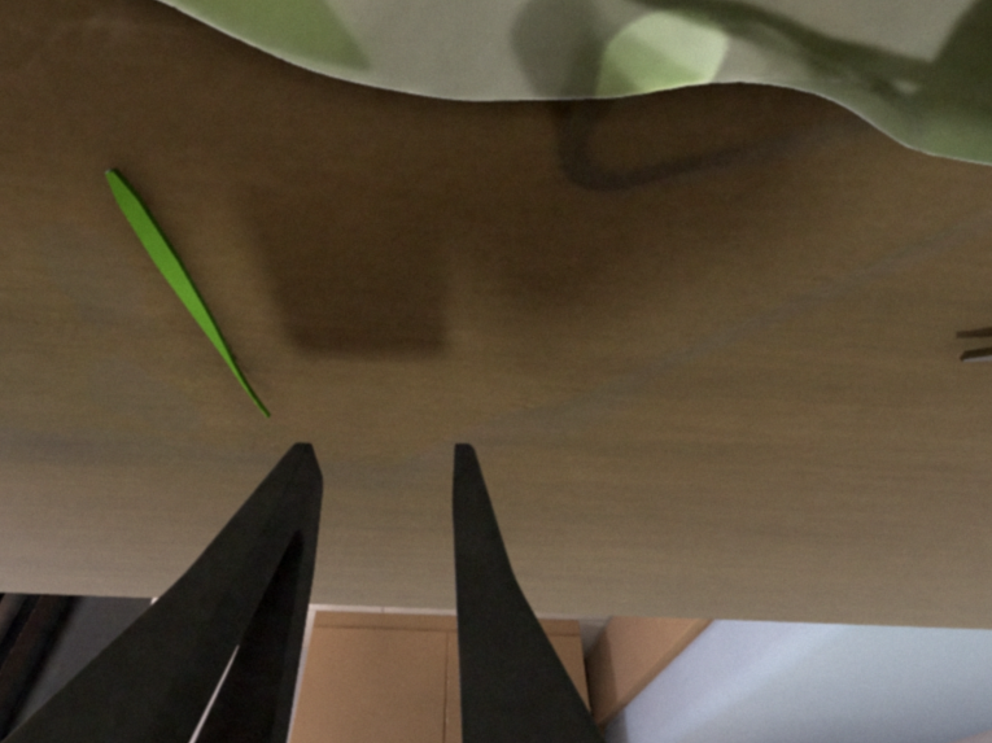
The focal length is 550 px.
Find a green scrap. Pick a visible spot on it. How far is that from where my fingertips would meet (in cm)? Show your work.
Where the fingertips would meet: pixel (386, 460), depth ≈ 10.8 cm
Green scrap: pixel (123, 187), depth ≈ 12.7 cm
Forward = object depth - fingertip depth = 12.7 - 10.8 = 1.9 cm
Right of the fingertips ≈ -6.3 cm
Down from the fingertips ≈ -5.9 cm
Total distance = sqrt(forward^2 + right^2 + down^2) = sqrt(1.9^2 + (-6.3)^2 + (-5.9)^2) = 8.8 cm
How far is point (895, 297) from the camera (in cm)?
15.0
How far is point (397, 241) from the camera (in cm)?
14.0
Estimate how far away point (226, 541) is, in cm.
7.8
